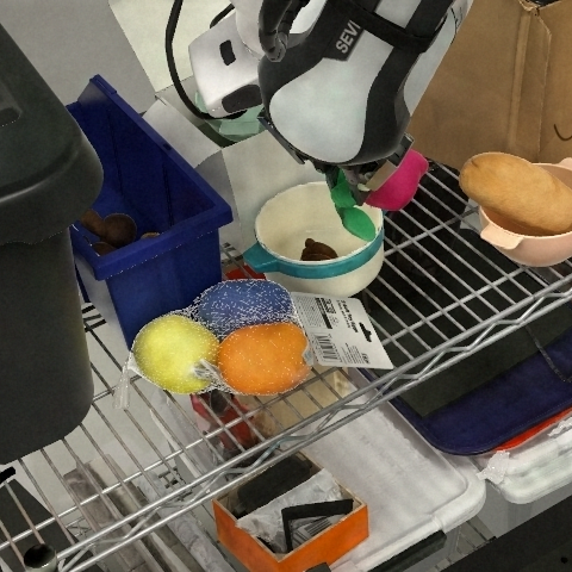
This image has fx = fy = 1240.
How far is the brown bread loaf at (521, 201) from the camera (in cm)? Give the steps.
Physical size ≈ 5.9 cm
Endpoints: (511, 221), (539, 167)
Size in pixels = √((539 − 511)² + (221 − 167)²) = 61 px
Depth = focal length × physical size / size in pixels = 1240 × 5.9 / 61 = 119.9 cm
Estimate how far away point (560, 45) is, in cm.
121.5
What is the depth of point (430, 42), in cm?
67.9
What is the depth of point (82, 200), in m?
0.92
